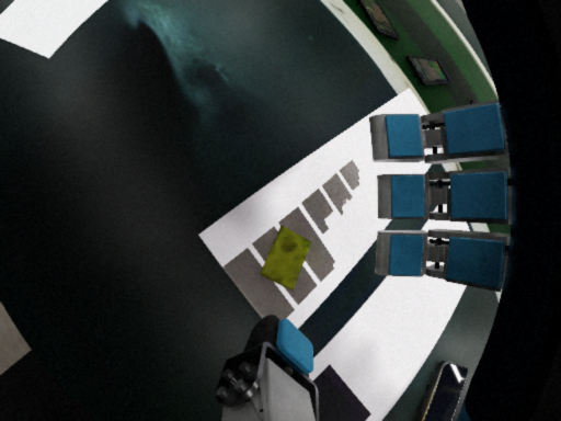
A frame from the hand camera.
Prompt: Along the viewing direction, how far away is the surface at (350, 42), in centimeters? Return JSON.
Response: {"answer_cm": 27.4}

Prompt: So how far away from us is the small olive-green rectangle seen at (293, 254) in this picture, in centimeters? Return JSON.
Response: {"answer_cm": 18.4}

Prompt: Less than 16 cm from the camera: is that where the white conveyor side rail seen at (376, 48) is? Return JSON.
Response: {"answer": false}

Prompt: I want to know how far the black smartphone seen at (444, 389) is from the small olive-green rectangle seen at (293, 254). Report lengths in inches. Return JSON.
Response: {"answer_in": 9.6}

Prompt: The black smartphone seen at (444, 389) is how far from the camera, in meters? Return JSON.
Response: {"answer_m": 0.220}

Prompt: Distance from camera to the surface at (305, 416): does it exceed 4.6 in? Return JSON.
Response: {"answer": false}

